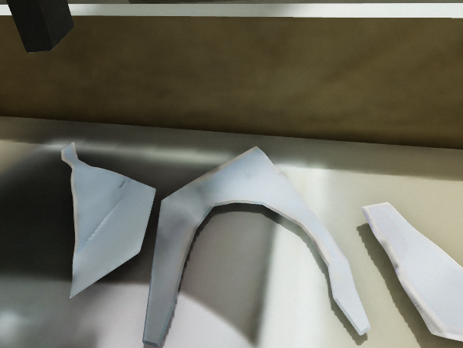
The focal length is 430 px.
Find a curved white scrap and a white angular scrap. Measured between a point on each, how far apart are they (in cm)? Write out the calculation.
Curved white scrap: pixel (177, 208), depth: about 19.2 cm
White angular scrap: pixel (108, 217), depth: about 19.2 cm
Offset across the image: about 3.1 cm
Depth offset = 19.2 - 19.2 = 0.0 cm
Straight-line distance = sqrt(offset across the image^2 + depth offset^2) = sqrt(3.1^2 + 0.0^2) = 3.1 cm
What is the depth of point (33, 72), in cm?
23.9
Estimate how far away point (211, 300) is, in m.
0.16
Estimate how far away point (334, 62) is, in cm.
19.0
